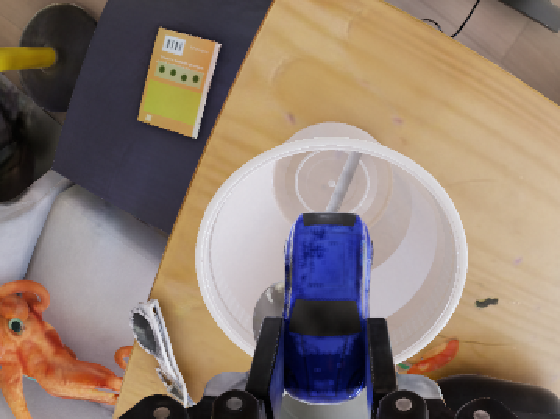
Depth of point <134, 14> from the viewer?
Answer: Maybe 79.4 cm.
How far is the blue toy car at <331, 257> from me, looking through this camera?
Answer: Roughly 14.8 cm.
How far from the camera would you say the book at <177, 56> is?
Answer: About 80.3 cm from the camera.
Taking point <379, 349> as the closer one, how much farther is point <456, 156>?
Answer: Point <456, 156> is farther by 17.1 cm.
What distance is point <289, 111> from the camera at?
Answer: That's 29.8 cm.
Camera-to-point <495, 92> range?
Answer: Around 27.6 cm.
